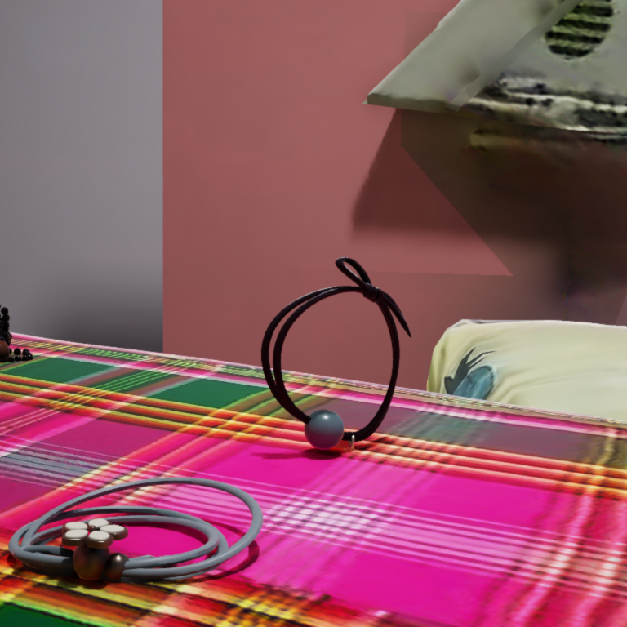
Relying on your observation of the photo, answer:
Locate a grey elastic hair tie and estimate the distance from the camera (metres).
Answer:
(113, 569), 0.215 metres

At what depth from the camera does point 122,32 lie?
2.025 m

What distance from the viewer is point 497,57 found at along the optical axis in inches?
39.31

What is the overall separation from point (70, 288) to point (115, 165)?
0.982 feet

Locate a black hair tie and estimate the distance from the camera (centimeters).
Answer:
[321,430], 30.7 centimeters

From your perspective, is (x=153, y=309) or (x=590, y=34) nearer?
(x=590, y=34)

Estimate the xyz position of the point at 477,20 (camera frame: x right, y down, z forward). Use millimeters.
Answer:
(174, -311, 992)

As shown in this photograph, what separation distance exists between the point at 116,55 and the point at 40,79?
0.178 meters

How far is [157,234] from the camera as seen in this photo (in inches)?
82.39

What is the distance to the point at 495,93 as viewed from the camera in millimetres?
1005

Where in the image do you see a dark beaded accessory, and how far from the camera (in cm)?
[5,353], 43.7 cm

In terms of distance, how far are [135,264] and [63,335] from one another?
239 millimetres

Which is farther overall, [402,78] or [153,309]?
[153,309]

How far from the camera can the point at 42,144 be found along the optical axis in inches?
81.62

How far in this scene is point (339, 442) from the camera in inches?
12.26

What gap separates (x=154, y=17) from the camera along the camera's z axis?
2.016 m

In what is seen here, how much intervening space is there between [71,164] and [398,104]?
1.240 meters

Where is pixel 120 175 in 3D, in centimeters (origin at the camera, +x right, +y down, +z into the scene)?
(-43.0, -30.6, 207.5)

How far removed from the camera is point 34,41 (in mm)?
2037

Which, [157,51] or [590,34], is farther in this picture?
[157,51]
